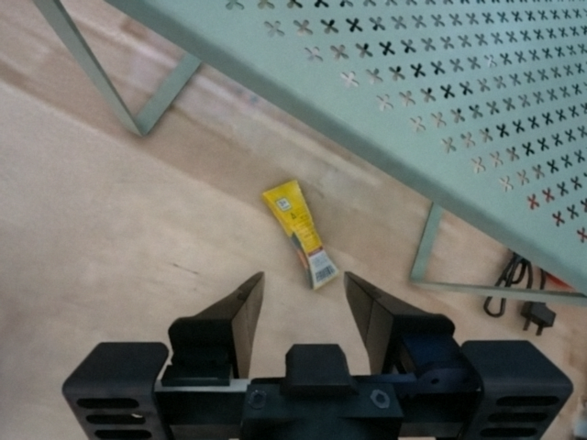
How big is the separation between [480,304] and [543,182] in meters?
0.225

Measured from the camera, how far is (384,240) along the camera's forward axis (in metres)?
0.258

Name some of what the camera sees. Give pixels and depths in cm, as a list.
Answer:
- small yellow package [308,247]: 20.9 cm
- light green mesh shelf [457,184]: 9.6 cm

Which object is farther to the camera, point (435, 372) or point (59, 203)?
point (59, 203)

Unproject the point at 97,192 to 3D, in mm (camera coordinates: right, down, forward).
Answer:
(-158, -22, 196)

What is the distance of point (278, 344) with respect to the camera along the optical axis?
213mm

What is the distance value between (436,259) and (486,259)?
0.074m

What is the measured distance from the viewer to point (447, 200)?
101 millimetres

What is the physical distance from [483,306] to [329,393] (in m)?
0.279

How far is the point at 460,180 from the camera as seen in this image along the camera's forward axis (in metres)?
0.097

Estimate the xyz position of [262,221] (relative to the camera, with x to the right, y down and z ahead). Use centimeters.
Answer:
(-2.9, 0.1, 22.7)

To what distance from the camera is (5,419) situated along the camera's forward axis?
160mm

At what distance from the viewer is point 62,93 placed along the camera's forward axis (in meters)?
0.201

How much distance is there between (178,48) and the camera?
23.4cm

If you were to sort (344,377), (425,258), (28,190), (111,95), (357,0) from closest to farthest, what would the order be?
1. (344,377)
2. (357,0)
3. (111,95)
4. (28,190)
5. (425,258)

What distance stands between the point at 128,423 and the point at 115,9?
319 millimetres

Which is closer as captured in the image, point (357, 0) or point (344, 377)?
point (344, 377)

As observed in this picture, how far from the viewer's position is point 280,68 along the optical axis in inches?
3.31
